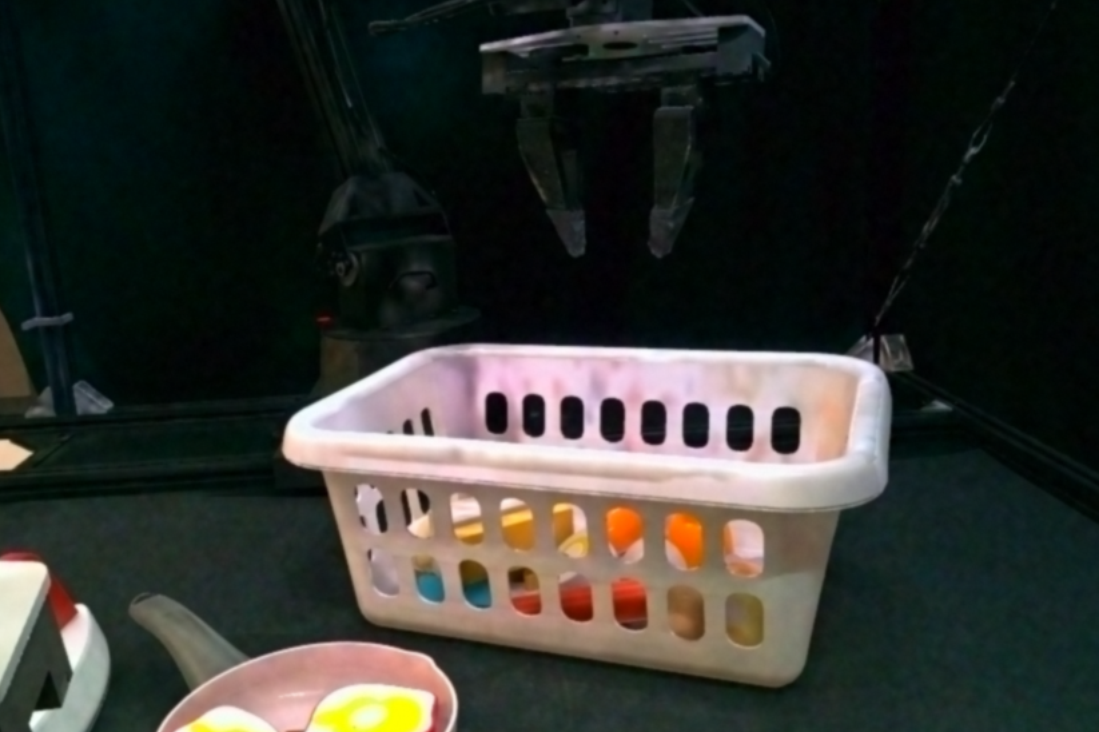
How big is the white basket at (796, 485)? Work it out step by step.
Real size: about 23.0 cm
Edges: (332, 506), (838, 520)
Size in the image = sqrt((838 - 332)^2 + (520 - 506)^2) = 506 px
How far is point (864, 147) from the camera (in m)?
0.870
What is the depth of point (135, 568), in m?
0.599
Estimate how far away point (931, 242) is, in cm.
81.8
